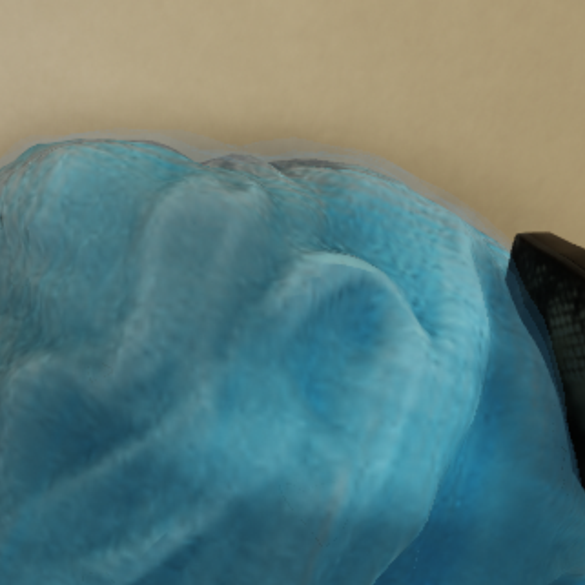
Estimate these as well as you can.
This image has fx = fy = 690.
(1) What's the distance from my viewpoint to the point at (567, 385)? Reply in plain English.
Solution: Looks like 11.2 centimeters.
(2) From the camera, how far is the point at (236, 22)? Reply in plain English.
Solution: About 14.0 centimeters from the camera.
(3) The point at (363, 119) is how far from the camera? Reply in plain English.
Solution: Depth: 15.8 centimeters.
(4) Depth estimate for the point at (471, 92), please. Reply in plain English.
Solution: It's 15.9 centimeters away.
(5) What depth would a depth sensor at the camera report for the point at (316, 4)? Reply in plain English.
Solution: Around 14.1 centimeters.
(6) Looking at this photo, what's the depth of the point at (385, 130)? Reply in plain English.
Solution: Looks like 16.1 centimeters.
